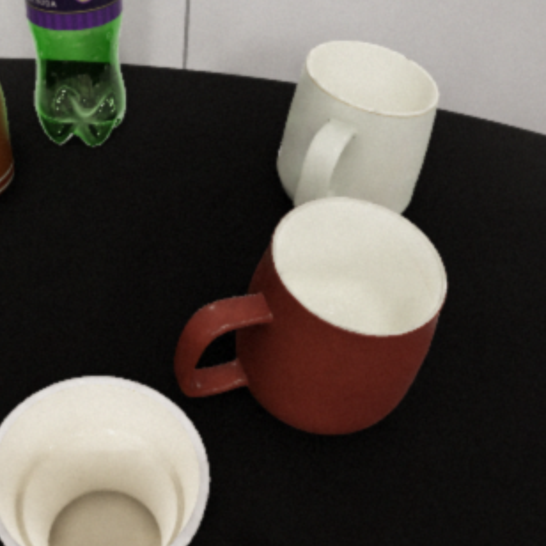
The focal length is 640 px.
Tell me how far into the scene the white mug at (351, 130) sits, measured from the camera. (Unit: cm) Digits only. 35.8
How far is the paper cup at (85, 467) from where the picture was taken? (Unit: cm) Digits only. 24.7
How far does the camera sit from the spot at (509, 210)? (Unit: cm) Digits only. 46.5
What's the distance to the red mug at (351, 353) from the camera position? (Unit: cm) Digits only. 25.7
